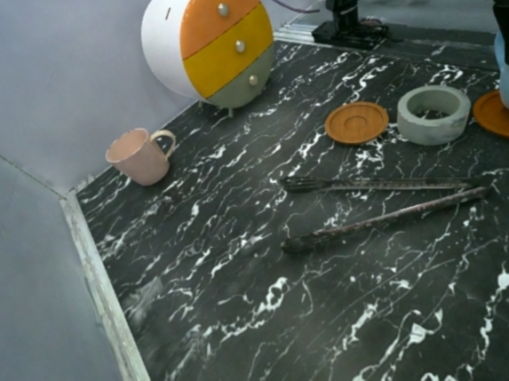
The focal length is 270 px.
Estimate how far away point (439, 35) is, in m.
0.595
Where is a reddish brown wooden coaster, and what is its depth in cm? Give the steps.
Pixel: (360, 115)
Opposite edges: (325, 123), (387, 123)
Size in the image = 387 - 325 = 62 px
Physical size ≈ 10.9 cm
Distance from the camera = focal length · physical size / size in the image = 270 · 10.9 / 62 = 47.5 cm
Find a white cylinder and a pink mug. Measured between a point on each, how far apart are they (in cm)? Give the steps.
White cylinder: pixel (207, 34), depth ≈ 49.3 cm
Pink mug: pixel (147, 168), depth ≈ 53.6 cm
Gap in the image plane ≈ 27.7 cm
Depth gap = 53.6 - 49.3 = 4.3 cm
Distance = √(gap in the image plane² + depth gap²) = √(27.7² + 4.3²) = 28.0 cm
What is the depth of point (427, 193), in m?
0.372
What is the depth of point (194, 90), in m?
0.537
